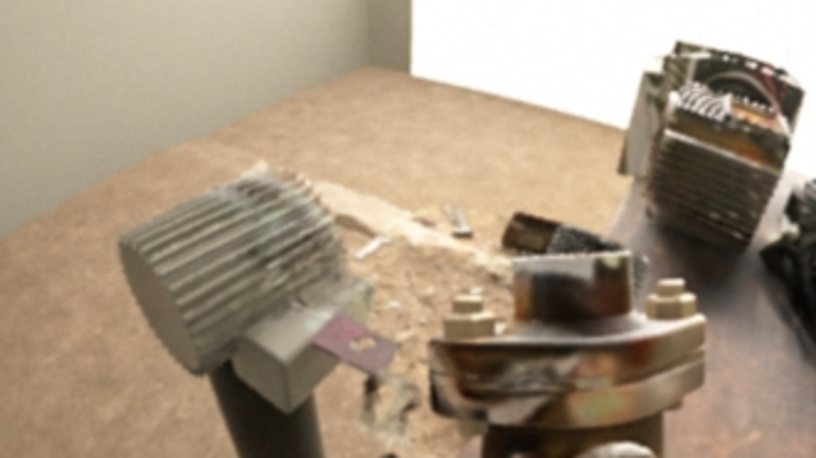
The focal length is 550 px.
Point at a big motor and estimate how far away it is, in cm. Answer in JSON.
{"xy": [282, 331], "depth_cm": 77.1}
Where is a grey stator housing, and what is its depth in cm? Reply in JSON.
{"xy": [703, 171], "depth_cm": 48.3}
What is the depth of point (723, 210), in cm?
48.7
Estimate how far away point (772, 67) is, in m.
0.591
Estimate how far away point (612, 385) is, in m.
0.116
